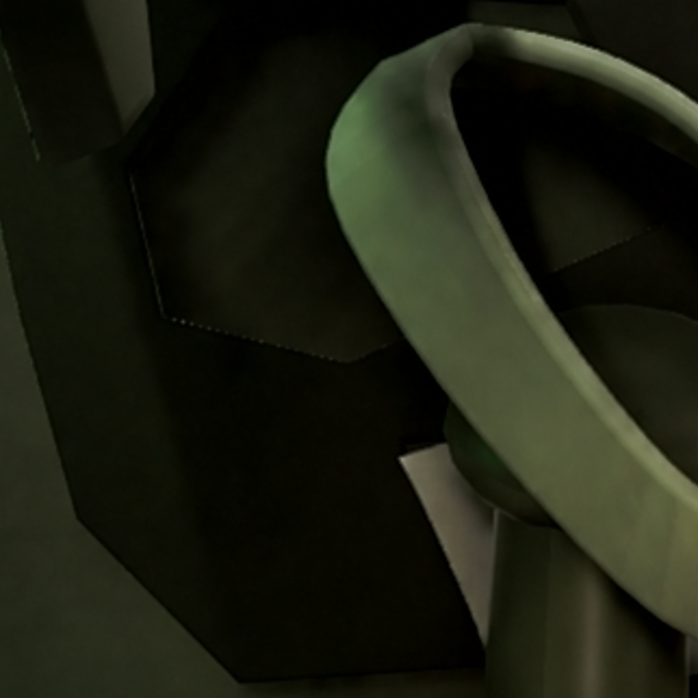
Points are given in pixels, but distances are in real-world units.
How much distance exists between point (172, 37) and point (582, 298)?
0.229 ft

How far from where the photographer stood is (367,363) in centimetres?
18.8

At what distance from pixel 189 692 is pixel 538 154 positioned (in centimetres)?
9.2

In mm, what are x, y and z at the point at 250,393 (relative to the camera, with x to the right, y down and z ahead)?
(-14, 6, 187)

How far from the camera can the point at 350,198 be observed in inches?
7.32

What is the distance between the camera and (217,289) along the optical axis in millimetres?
195

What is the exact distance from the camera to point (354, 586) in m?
0.181

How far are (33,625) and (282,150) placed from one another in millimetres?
76

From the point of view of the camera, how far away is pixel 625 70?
0.171 m

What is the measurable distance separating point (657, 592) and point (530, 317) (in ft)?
0.110

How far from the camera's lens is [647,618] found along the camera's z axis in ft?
0.520

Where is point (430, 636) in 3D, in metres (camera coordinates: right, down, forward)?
(0.011, 0.038, 0.180)

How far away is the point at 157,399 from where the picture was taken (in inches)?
7.33

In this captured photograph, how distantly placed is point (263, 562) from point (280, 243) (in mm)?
47

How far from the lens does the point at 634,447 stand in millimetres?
144

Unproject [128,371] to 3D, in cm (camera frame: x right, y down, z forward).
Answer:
(-3.0, 0.3, 18.7)

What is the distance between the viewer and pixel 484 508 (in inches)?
7.08
